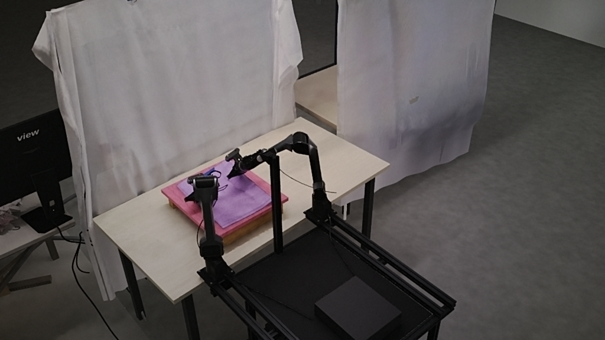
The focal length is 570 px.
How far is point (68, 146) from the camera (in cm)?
265.5
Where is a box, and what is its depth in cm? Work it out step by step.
Position in the image: (371, 314)
Endpoints: (329, 292), (385, 336)
Size in the image = sqrt((385 - 329)^2 + (336 - 292)^2) = 71 px
True size ≈ 27.3 cm
Depth = focal length * true size / size in the image = 570 * 27.3 / 71 = 219.2 cm
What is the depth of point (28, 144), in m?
2.524
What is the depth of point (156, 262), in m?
2.510
